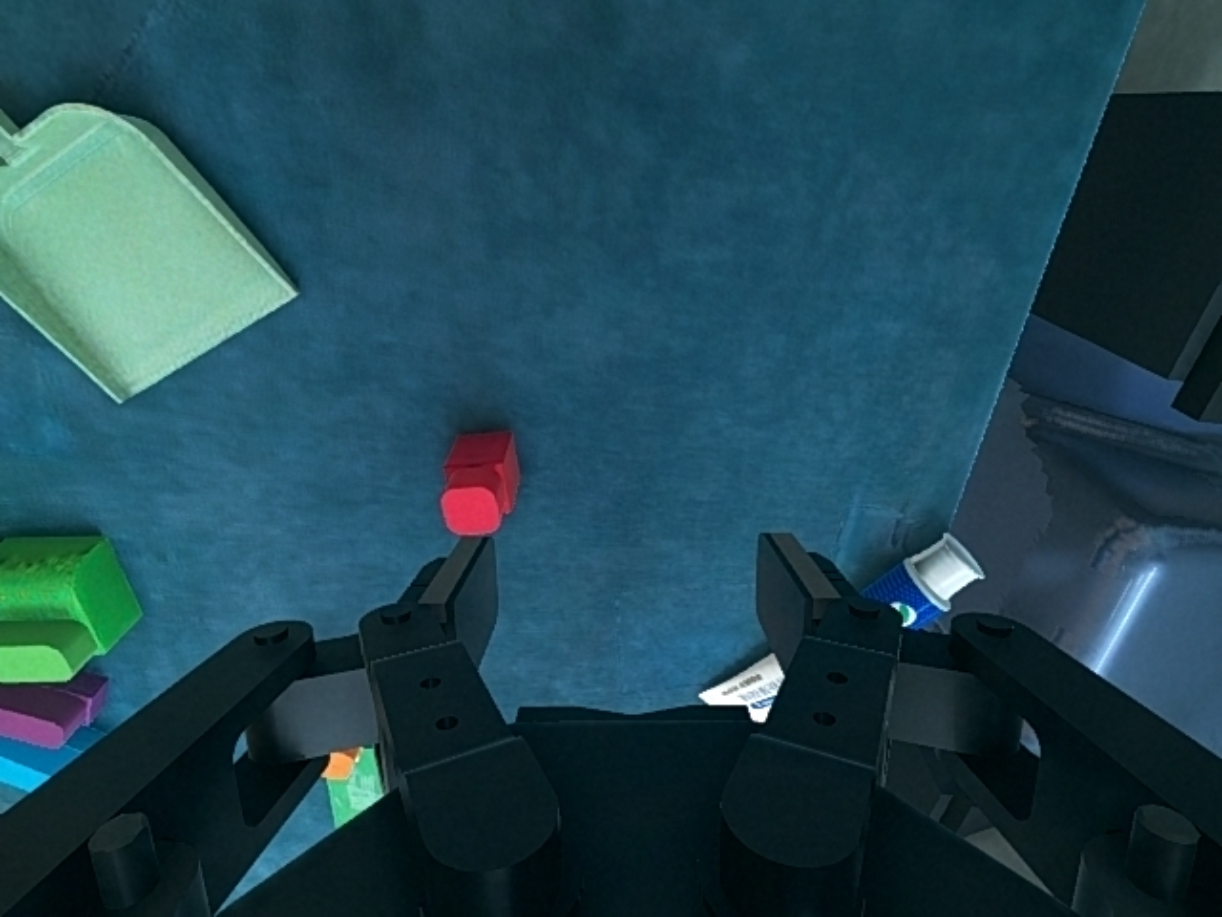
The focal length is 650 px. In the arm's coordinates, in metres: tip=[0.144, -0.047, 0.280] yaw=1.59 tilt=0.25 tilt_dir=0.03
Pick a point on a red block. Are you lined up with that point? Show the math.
Red block: at (472, 486)
Spot straight below the gripper: (618, 319)
Error right in the image: about -0.073 m
Error up in the image: about -0.066 m
Image right, in the arm's axes = (cos(yaw), sin(yaw)) = (cos(1.59), sin(1.59)) = (-0.019, 1.000)
Image up, in the arm's axes = (-sin(yaw), cos(yaw)) = (-1.000, -0.019)
Move = error right * image right + error up * image up = -0.073 * (-0.019, 1.000) + (-0.066) * (-1.000, -0.019) = (0.067, -0.072) m
Target = tip + move = (0.144, -0.047) + (0.067, -0.072) = (0.211, -0.119) m
Length of the move = sqrt(0.067^2 + (-0.072)^2) = 0.098 m
Lined up (within 0.02 m)? 0.098 >= 0.02, so no
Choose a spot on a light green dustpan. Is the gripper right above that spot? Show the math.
Light green dustpan: at (163, 285)
Spot straight below the gripper: (618, 319)
Error right in the image: about -0.231 m
Error up in the image: about 0.022 m
Image right, in the arm's axes = (cos(yaw), sin(yaw)) = (cos(1.59), sin(1.59)) = (-0.019, 1.000)
Image up, in the arm's axes = (-sin(yaw), cos(yaw)) = (-1.000, -0.019)
Move = error right * image right + error up * image up = -0.231 * (-0.019, 1.000) + 0.022 * (-1.000, -0.019) = (-0.018, -0.231) m
Target = tip + move = (0.144, -0.047) + (-0.018, -0.231) = (0.126, -0.278) m
Length of the move = sqrt((-0.018)^2 + (-0.231)^2) = 0.232 m
Lined up (within 0.02 m)? 0.232 >= 0.02, so no
